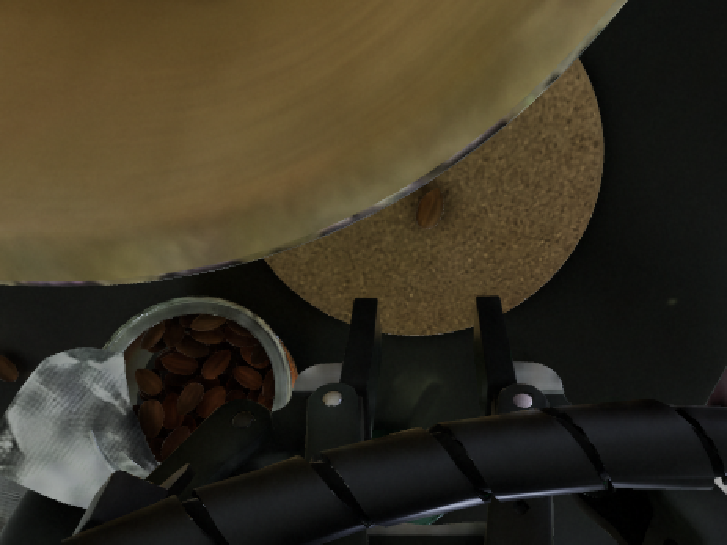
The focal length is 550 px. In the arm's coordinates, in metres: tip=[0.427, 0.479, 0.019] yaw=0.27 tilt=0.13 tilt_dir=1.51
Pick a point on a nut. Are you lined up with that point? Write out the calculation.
Nut: at (427, 204)
Spot straight below the gripper: (419, 204)
Offset right in the picture: about 0.004 m
Offset up in the picture: about 0.000 m
Picture right, in the arm's axes = (cos(yaw), sin(yaw)) = (cos(0.27), sin(0.27)) = (0.964, 0.267)
Picture up, in the arm's axes = (-sin(yaw), cos(yaw)) = (-0.267, 0.964)
Move = offset right * picture right + offset up * picture up = 0.004 * (0.964, 0.267) + 0.000 * (-0.267, 0.964) = (0.004, 0.001) m
Target = tip + move = (0.427, 0.479) + (0.004, 0.001) = (0.431, 0.480) m
Distance to move = sqrt(0.004^2 + 0.001^2) = 0.004 m
Lined up (within 0.02 m)? 0.004 < 0.02, so yes
